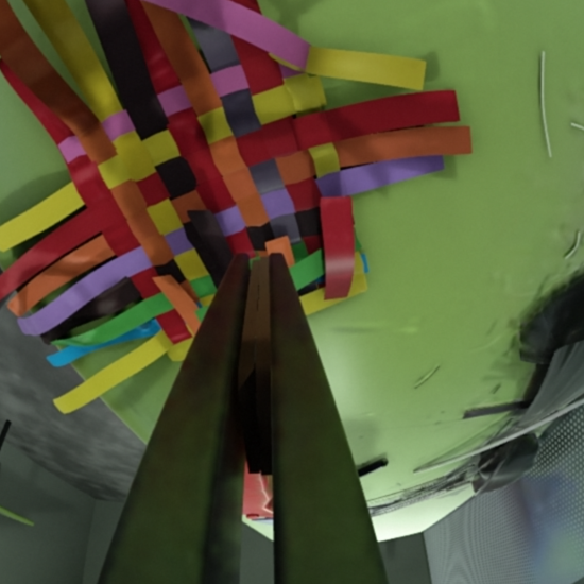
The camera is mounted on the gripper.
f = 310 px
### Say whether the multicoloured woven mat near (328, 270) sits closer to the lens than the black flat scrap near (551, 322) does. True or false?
True

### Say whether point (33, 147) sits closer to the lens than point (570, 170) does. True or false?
True

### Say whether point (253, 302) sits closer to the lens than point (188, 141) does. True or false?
True

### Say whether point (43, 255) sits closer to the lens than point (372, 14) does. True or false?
False

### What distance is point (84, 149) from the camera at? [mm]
Approximately 113 millimeters

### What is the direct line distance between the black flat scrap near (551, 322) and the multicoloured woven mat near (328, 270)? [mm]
Approximately 219 millimeters

